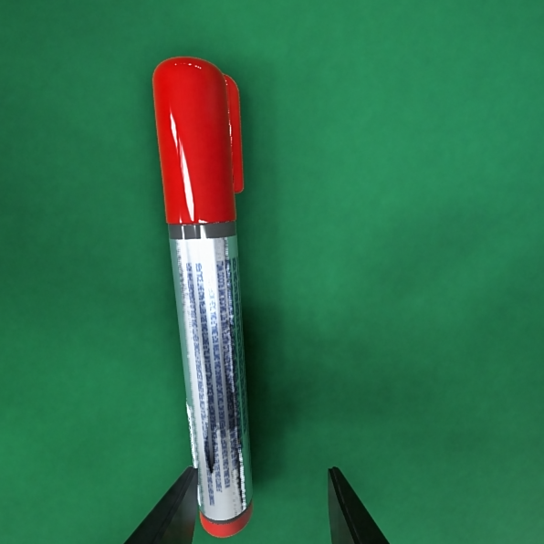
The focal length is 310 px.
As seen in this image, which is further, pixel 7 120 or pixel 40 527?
pixel 40 527

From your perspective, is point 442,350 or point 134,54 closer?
point 134,54

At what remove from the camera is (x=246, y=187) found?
0.09m

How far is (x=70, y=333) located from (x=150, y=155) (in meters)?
0.06

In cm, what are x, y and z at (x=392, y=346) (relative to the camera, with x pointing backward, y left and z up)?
(-9.9, -3.9, -2.4)

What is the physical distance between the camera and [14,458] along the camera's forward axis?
0.335 feet

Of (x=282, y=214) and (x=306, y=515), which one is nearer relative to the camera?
(x=282, y=214)

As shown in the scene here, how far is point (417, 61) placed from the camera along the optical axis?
0.268 feet

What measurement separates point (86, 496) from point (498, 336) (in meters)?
0.15

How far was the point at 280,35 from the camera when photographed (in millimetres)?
79

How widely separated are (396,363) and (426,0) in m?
0.10

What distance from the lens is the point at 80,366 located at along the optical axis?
0.316 ft

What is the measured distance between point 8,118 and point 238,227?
65 millimetres

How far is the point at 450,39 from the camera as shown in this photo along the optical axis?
0.265ft

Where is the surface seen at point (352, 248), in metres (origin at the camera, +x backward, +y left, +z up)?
(-0.092, -0.024, 0.007)

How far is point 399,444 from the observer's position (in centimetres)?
10.7

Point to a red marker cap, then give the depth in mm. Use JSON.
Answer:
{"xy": [194, 99], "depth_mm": 66}

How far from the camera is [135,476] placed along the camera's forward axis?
0.10 m
